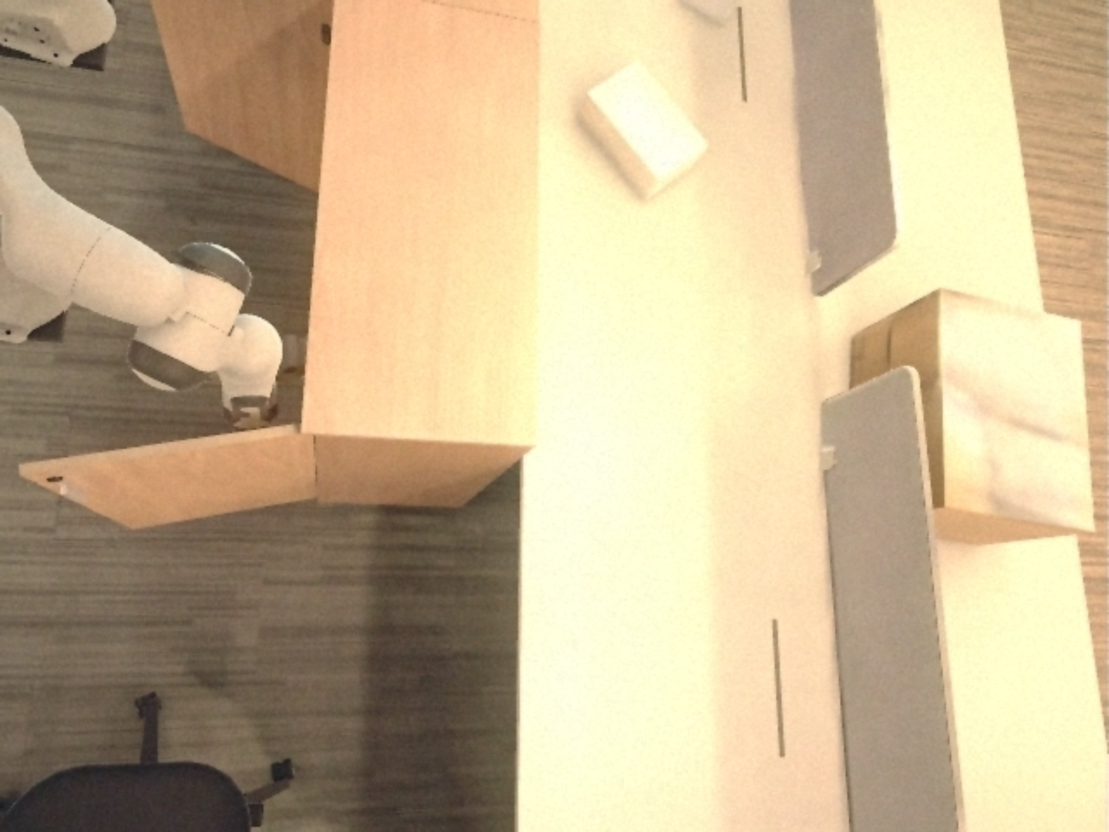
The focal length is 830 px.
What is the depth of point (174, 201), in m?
2.322
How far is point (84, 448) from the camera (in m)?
2.117
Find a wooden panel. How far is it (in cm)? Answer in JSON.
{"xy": [108, 484], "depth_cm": 149.0}
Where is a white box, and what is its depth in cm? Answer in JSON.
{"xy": [669, 146], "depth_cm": 180.6}
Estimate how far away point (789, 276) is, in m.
1.915
